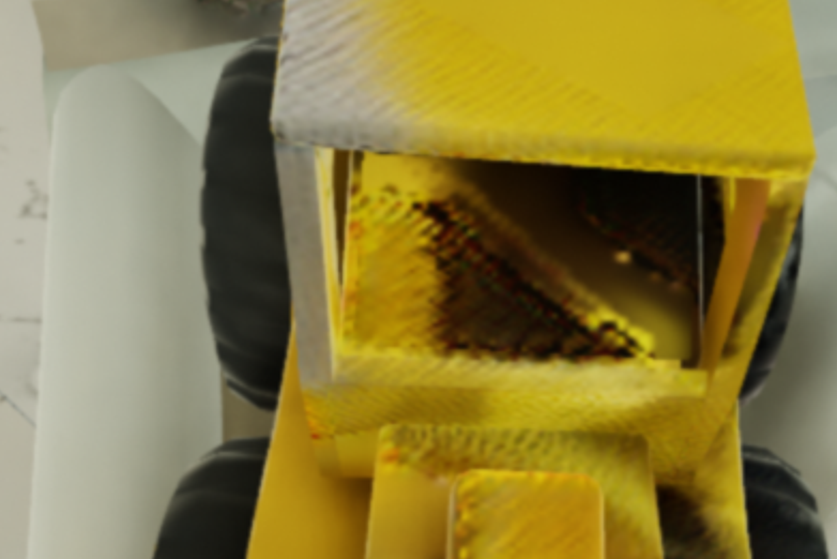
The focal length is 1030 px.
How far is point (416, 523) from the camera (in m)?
0.087
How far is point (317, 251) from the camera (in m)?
0.081
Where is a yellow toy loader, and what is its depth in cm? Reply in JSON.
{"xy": [553, 144], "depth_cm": 7.5}
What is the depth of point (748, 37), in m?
0.082
